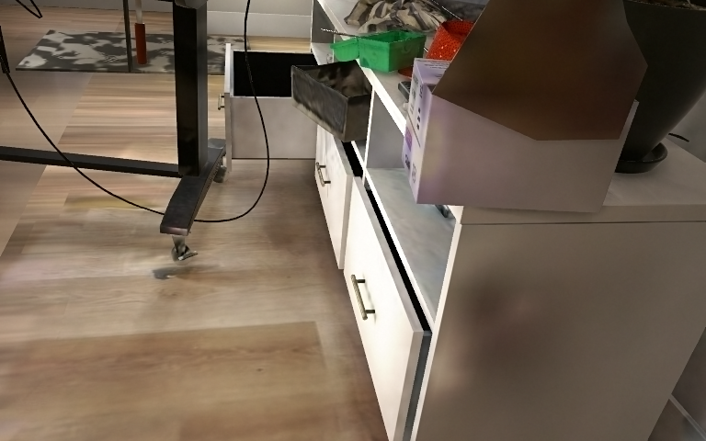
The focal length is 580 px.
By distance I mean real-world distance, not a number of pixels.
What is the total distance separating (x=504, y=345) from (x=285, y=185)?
1.299m

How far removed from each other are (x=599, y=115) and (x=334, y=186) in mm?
869

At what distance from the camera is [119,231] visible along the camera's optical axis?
5.522ft

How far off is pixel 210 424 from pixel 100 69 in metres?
2.306

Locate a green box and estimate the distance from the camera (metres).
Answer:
[386,51], 1.148 metres

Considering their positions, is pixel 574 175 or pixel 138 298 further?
pixel 138 298

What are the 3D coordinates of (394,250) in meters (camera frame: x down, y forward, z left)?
(0.070, 1.362, -0.098)

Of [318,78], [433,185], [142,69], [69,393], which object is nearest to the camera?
[433,185]

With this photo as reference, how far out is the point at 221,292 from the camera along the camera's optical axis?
4.879 feet

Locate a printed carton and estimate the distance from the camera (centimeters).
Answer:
[567,123], 66.6 centimeters

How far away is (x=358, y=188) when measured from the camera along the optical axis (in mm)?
1226

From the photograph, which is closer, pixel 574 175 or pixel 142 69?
pixel 574 175

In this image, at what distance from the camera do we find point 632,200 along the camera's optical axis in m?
0.773

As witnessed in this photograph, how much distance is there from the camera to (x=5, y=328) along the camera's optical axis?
1.307 m

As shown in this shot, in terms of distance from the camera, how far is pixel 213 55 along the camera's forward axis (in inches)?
128.80

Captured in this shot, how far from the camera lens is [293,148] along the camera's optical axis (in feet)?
5.979

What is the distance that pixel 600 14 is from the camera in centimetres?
60.7

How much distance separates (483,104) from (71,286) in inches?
47.48

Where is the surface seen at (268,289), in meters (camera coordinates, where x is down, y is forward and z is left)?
(0.180, 1.515, 0.218)
